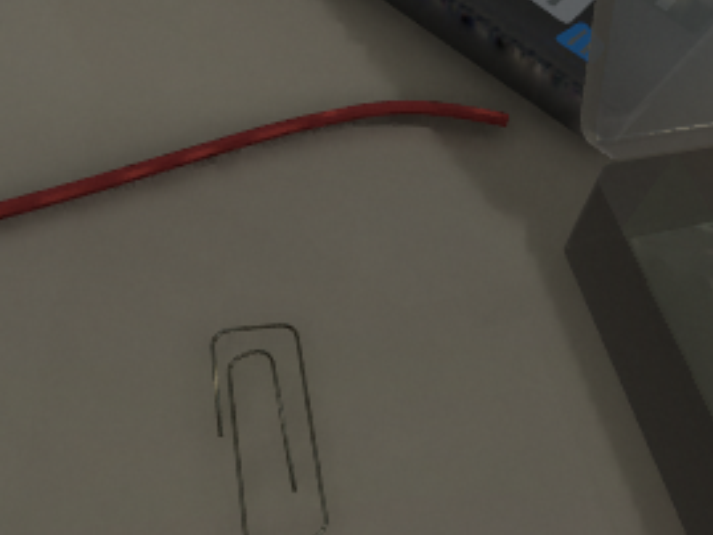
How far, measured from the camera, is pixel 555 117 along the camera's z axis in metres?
0.199

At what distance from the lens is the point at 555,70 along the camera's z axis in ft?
0.620

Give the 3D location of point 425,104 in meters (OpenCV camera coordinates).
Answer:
(0.025, -0.051, 0.190)

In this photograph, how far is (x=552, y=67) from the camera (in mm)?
190

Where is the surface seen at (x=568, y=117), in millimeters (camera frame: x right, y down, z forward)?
(75, -51, 194)

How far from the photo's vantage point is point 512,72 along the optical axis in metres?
0.201

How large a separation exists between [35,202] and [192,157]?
4.0 cm

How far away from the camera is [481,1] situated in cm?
20.5

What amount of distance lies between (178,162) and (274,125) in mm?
29

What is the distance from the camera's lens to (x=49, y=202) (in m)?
0.174

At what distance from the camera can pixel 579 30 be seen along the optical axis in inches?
7.85

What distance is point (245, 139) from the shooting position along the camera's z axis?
18.5 cm

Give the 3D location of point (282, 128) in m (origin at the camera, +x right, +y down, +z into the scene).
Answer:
(-0.019, -0.041, 0.187)

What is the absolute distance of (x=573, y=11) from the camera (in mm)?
205
